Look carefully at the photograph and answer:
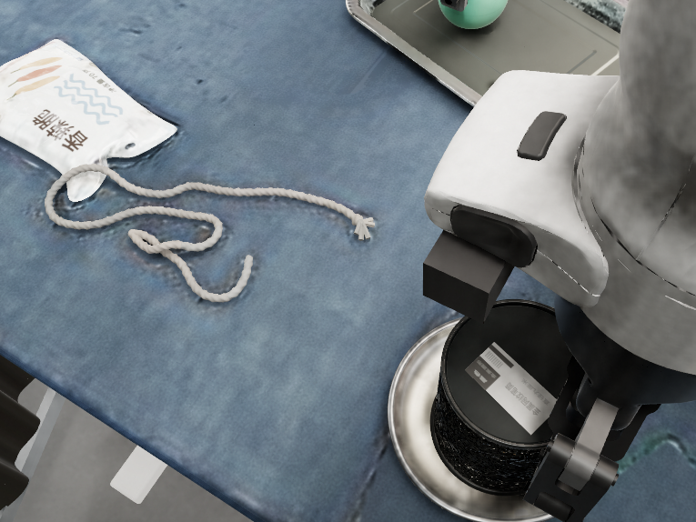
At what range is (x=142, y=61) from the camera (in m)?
0.648

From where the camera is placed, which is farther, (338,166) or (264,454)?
(338,166)

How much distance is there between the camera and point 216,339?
0.500 m

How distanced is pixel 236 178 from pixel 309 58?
0.469 ft

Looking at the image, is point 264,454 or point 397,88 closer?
point 264,454

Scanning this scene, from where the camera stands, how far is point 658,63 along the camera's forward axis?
14.7cm

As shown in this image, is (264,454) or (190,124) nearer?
(264,454)

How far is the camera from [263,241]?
53.9 cm

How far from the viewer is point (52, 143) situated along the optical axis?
1.914ft

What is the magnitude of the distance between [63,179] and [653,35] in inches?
20.16

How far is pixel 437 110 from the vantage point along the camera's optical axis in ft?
1.947

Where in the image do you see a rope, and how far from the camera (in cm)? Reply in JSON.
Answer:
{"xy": [269, 191], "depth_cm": 55.6}

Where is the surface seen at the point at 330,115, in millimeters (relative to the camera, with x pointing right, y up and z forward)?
(-15, 123, 599)

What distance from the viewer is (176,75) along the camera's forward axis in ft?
2.085

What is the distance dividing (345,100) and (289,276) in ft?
0.580

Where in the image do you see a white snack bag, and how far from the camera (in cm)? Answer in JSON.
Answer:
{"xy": [42, 97], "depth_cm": 60.4}

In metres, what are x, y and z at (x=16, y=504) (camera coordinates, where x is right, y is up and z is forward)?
(-0.505, -0.371, 1.078)

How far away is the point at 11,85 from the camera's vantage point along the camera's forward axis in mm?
618

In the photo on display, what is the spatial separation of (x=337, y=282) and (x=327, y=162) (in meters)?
0.112
